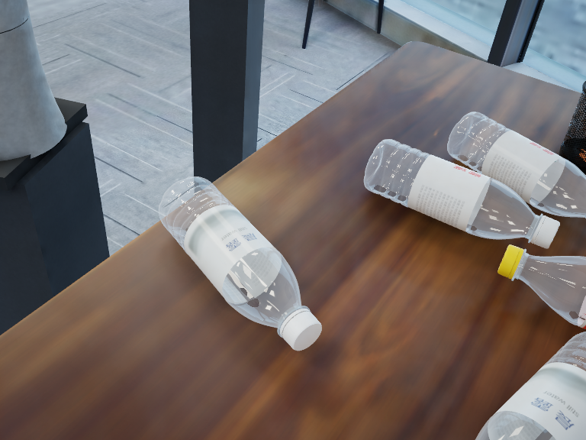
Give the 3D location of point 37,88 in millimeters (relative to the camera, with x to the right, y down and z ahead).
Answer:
(-283, -145, 654)

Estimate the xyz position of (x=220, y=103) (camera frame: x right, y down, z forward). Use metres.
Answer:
(-0.184, -0.294, 1.497)

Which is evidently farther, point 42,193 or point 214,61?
point 214,61

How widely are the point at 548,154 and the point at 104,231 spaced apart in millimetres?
608

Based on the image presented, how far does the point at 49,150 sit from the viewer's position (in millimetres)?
703

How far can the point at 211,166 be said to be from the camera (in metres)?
1.629

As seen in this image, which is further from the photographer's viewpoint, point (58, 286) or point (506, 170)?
point (58, 286)

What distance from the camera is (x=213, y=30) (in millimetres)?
1380

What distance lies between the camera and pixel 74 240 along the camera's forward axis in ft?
2.590

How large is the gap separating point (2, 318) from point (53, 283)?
0.134m

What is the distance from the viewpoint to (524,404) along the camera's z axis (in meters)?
0.421

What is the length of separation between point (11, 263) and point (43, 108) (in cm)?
21.0

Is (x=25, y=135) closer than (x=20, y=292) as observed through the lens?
Yes

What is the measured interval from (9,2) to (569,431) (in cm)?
61.8

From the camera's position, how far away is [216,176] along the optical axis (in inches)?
64.78

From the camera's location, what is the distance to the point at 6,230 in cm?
70.8

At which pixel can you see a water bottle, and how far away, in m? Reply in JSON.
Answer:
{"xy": [484, 209], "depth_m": 0.608}

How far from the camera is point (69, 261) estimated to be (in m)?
0.788
